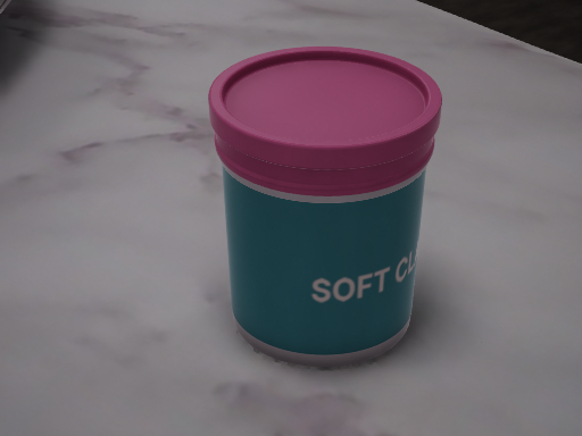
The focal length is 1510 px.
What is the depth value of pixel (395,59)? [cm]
Depth: 45.8 centimetres.
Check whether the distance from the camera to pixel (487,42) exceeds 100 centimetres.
No
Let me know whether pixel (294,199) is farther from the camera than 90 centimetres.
No
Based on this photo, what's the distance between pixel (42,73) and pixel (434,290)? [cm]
Around 22.6 centimetres.
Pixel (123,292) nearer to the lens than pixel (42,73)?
Yes
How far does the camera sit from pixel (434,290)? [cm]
I'd estimate 49.2 centimetres.
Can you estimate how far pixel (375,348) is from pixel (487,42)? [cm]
roughly 24.9 centimetres
